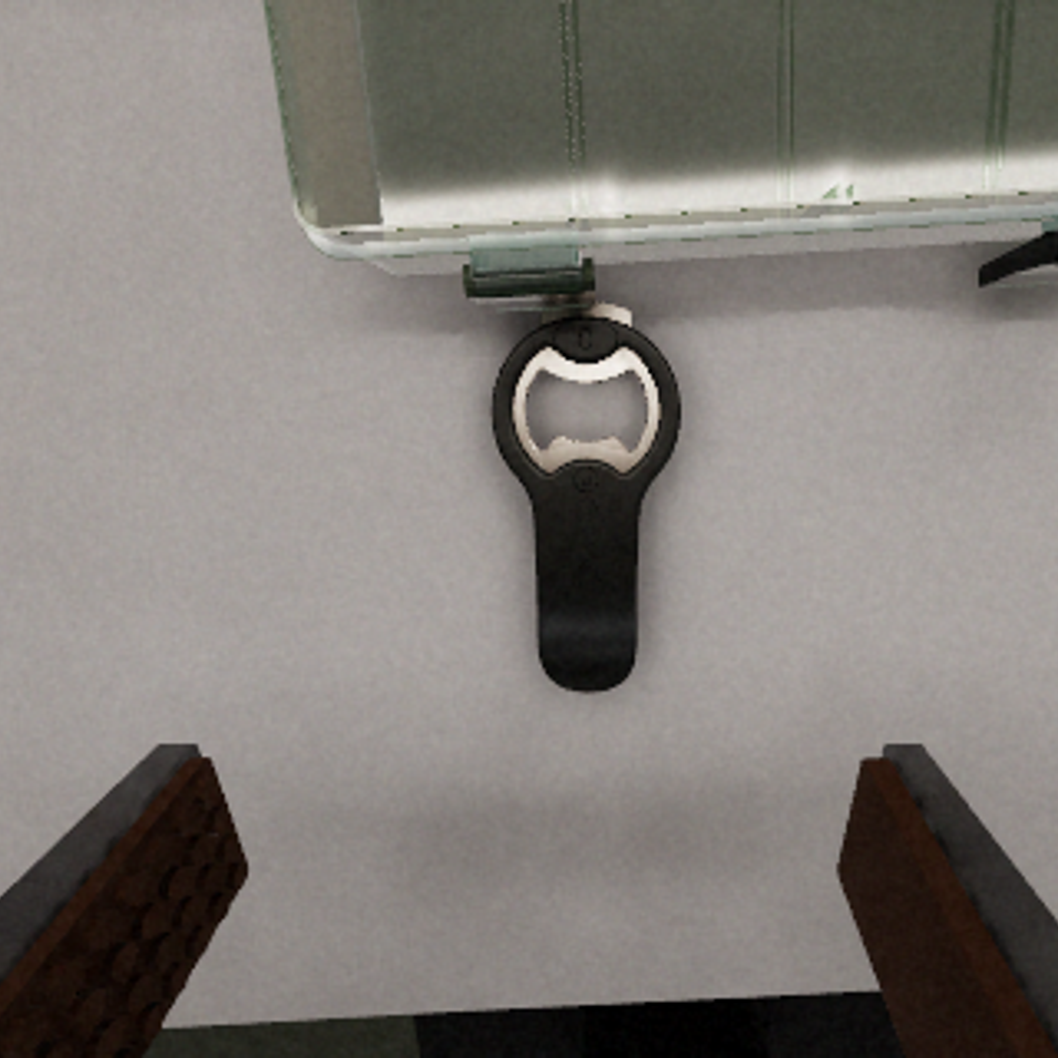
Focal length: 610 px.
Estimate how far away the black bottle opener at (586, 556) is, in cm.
15.4
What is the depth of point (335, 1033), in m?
1.071
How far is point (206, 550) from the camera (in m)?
0.162
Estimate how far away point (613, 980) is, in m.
0.191
